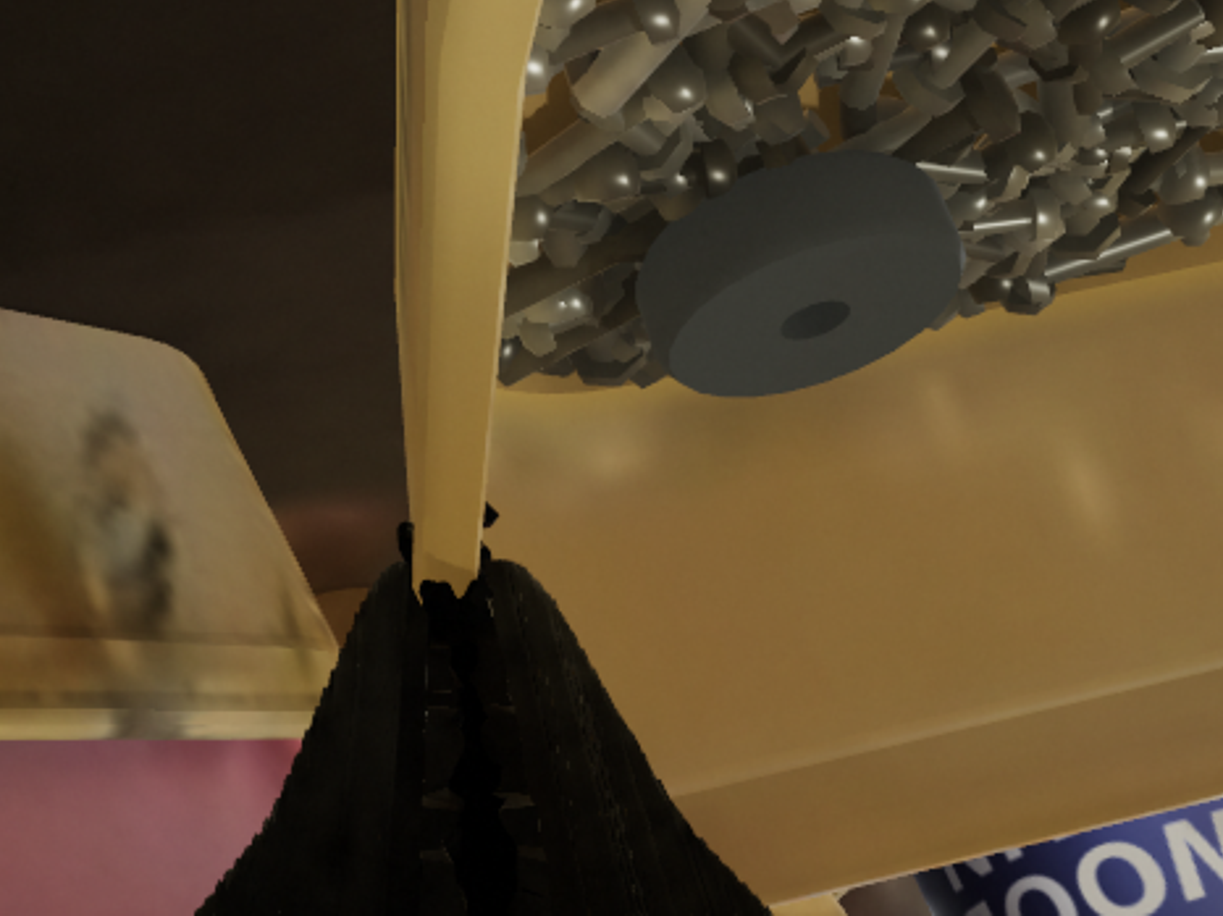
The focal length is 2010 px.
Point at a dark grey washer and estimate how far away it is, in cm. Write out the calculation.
Pixel: (872, 274)
Edge pixels: (646, 330), (952, 215)
Size in the image = √((952 − 646)² + (330 − 215)²) = 327 px
Actual size ≈ 3.0 cm
Depth = focal length × actual size ÷ size in the image = 2010 × 3.0 ÷ 327 = 18.4 cm
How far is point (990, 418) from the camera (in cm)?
22.2
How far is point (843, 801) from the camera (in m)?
0.21
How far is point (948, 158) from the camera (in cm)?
19.2
